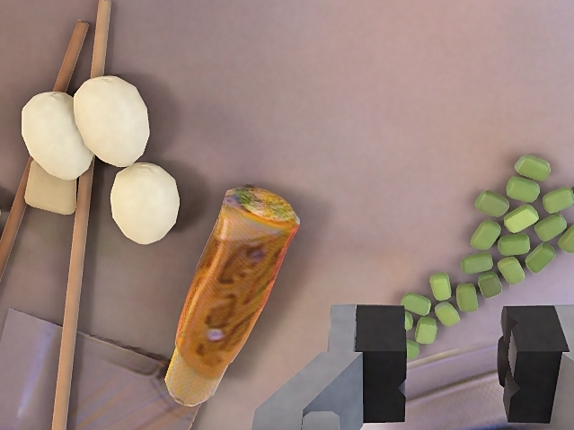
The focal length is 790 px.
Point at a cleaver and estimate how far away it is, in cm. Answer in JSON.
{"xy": [125, 380], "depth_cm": 34.7}
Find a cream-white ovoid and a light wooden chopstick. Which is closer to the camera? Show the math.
Cream-white ovoid: pixel (67, 160), depth ≈ 27.0 cm
Light wooden chopstick: pixel (75, 283), depth ≈ 31.2 cm
Comparison: 27.0 < 31.2
Answer: cream-white ovoid
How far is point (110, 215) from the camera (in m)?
0.301
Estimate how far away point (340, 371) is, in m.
0.136
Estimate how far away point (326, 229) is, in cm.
30.5
